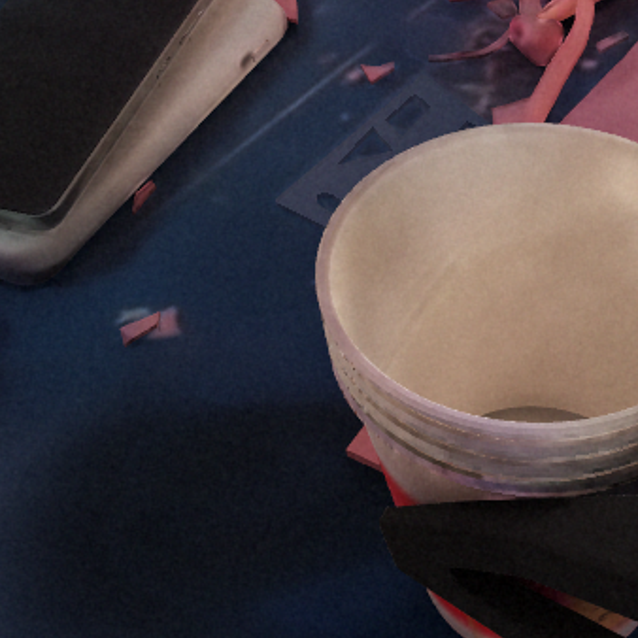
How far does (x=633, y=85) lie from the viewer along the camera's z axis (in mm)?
418

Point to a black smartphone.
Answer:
(97,48)

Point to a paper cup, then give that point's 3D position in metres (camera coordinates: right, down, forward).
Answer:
(501,289), at (0.038, -0.006, 0.255)

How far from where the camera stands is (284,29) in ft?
1.518

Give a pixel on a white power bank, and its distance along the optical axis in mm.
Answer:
(170, 110), 425 mm

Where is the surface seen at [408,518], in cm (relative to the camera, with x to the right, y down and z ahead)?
(1.5, 3.4, 21.0)

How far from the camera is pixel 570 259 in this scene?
0.810 feet

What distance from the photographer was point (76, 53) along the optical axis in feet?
1.433

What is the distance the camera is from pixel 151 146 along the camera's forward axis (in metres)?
0.417

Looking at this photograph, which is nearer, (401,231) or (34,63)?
(401,231)

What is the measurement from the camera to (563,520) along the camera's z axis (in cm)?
18.4

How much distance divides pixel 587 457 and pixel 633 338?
0.215ft

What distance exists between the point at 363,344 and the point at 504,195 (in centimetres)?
4.2

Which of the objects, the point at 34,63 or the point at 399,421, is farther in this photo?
the point at 34,63

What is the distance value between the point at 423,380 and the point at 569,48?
20.0cm

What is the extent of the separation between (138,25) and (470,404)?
0.771 feet

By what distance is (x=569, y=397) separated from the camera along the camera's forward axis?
27.1cm

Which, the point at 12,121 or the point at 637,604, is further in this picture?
the point at 12,121

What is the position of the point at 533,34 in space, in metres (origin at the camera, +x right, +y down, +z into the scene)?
(0.075, -0.100, 0.432)

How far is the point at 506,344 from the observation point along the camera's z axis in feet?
0.867
